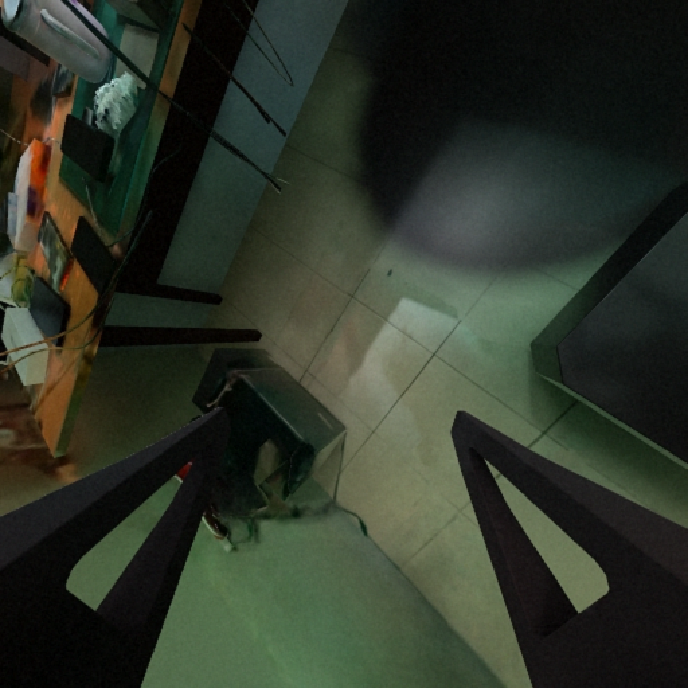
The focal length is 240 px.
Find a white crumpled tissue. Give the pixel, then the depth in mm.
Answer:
(106, 100), 352 mm

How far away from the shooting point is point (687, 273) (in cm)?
46.6

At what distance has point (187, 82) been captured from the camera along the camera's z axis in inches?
30.26

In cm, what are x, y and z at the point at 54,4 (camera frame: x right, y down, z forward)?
(-39.1, -45.8, 32.5)

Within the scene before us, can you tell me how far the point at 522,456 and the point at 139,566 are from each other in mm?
118

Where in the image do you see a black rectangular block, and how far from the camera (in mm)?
(97,160), 379 mm

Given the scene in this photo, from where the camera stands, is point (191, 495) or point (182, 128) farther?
point (182, 128)

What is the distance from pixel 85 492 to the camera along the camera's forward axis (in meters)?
0.05

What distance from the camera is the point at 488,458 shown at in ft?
0.27

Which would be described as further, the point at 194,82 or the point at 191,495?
the point at 194,82

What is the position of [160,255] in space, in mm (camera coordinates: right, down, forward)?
(-769, -369, 1009)

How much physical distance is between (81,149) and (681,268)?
1111 mm

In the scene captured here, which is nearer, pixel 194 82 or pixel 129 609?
pixel 129 609

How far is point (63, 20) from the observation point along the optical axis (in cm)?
33.5

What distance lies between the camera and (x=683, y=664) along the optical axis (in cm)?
3.7

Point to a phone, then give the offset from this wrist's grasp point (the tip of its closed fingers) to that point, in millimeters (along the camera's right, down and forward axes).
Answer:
[47, 239], offset (-620, -251, 397)

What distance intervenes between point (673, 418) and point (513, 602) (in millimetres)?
736

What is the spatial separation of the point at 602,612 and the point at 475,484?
4.2 cm

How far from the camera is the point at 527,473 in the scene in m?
0.07

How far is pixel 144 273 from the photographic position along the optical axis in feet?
3.29
